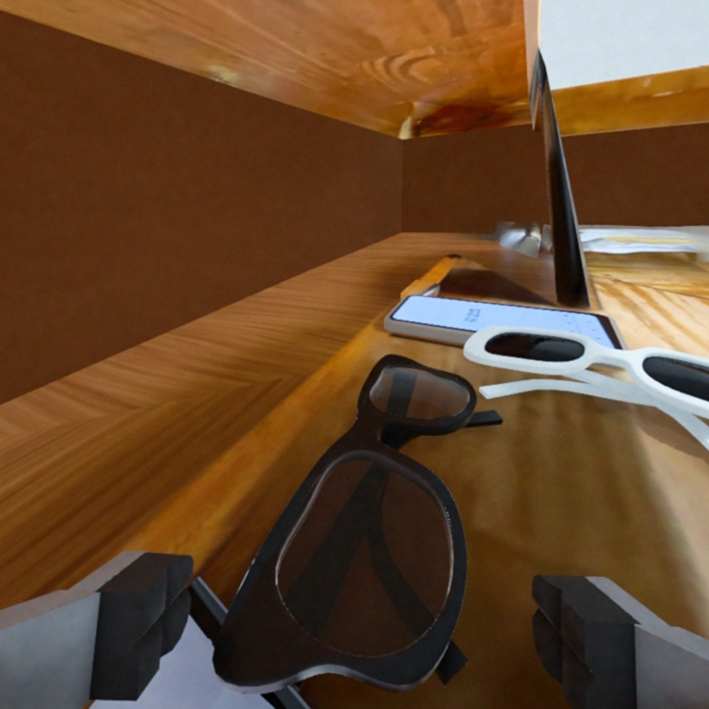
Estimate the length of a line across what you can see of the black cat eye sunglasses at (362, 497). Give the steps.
Physical size ≈ 13.7 cm
Edge pixels: (338, 673), (383, 356)
Size in the image = √((383 - 338)² + (673 - 356)²) = 320 px
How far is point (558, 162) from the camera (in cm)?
29.9
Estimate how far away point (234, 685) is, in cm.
7.4
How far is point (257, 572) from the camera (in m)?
0.091
